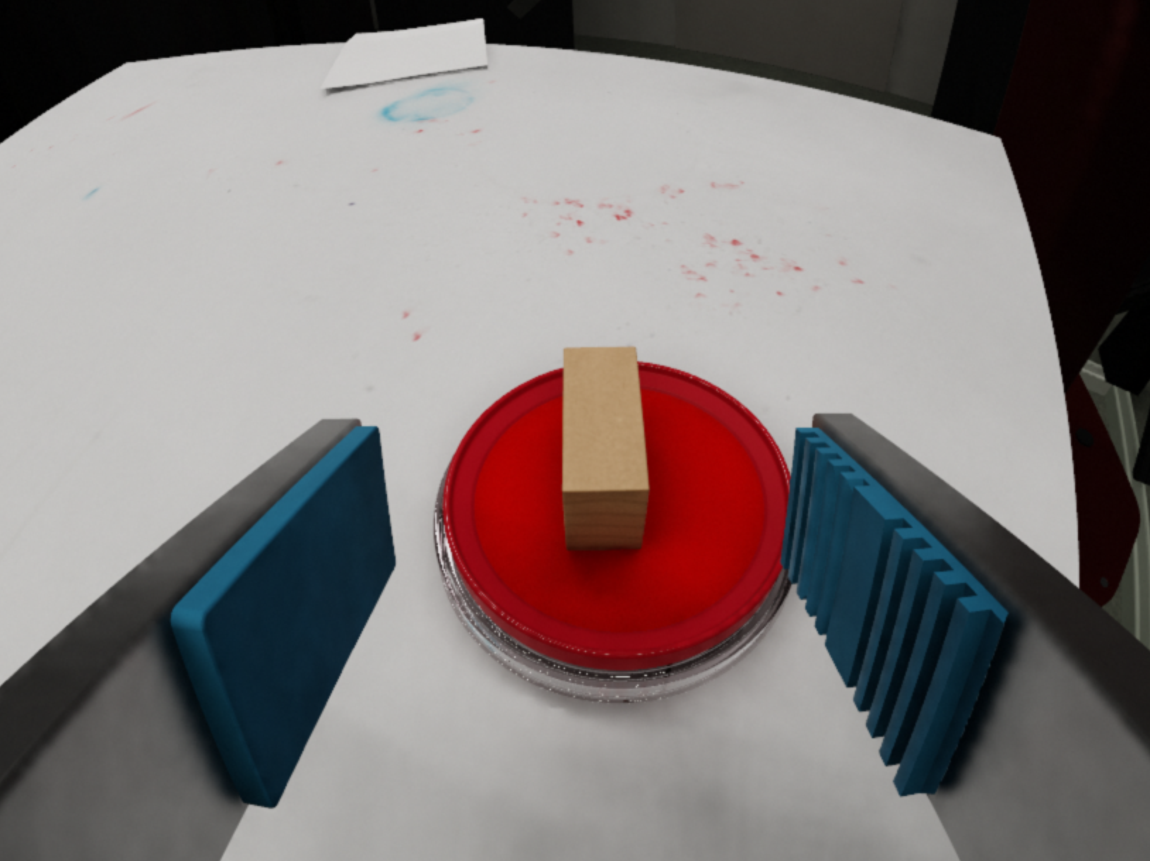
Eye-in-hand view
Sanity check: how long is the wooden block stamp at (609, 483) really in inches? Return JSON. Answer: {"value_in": 1.6}
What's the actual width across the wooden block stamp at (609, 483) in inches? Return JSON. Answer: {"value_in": 0.6}
